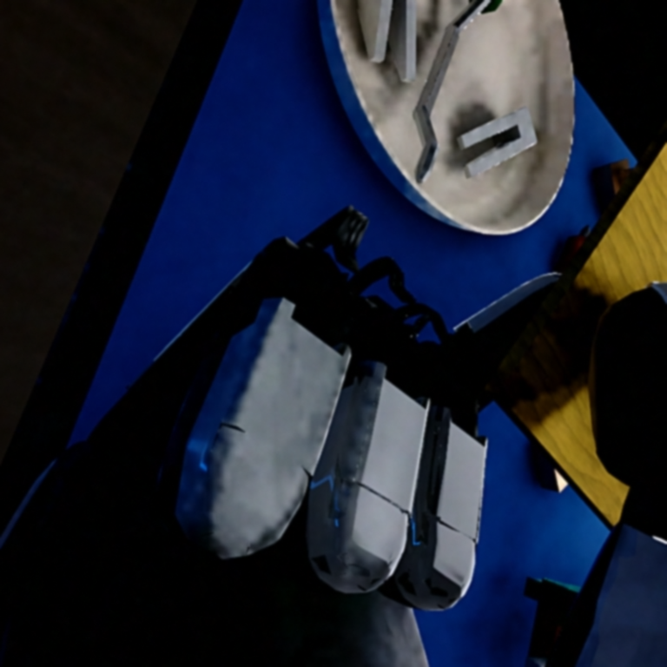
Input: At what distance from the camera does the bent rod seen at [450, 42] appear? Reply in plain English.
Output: Around 0.250 meters.
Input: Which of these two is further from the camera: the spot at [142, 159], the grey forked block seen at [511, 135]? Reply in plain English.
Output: I think the grey forked block seen at [511, 135].
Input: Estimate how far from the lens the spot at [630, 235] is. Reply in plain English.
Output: Looks like 0.111 meters.
